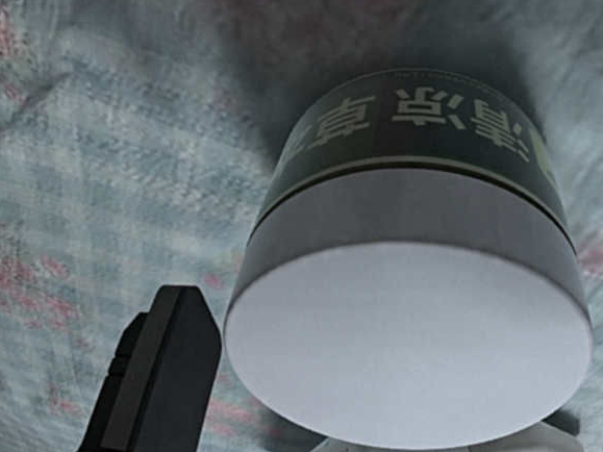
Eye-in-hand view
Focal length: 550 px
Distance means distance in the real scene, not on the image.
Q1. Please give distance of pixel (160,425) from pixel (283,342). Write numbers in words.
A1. twenty-six millimetres

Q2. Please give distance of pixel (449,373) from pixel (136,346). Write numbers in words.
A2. fifty-six millimetres

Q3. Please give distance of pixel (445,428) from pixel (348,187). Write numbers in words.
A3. fifty-eight millimetres

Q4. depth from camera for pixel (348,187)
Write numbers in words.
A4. eighty-four millimetres

